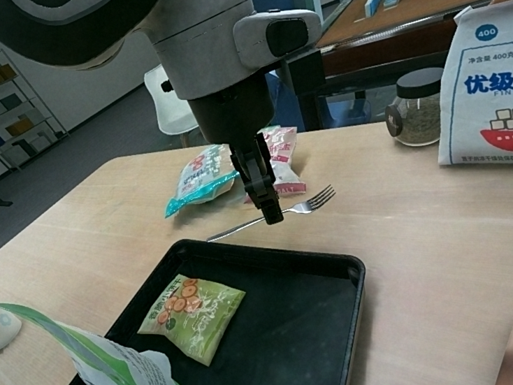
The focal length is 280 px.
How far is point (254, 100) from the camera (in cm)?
24.0
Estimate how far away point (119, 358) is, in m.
0.18
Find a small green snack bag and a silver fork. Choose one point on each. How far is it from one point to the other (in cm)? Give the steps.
Small green snack bag: pixel (186, 322), depth: about 32.8 cm
Silver fork: pixel (302, 209), depth: about 34.5 cm
Difference across the image: about 19.1 cm
Depth difference = 34.5 - 32.8 = 1.7 cm
Total distance = sqrt(difference across the image^2 + depth difference^2) = sqrt(19.1^2 + 1.7^2) = 19.2 cm
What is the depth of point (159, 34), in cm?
20.7
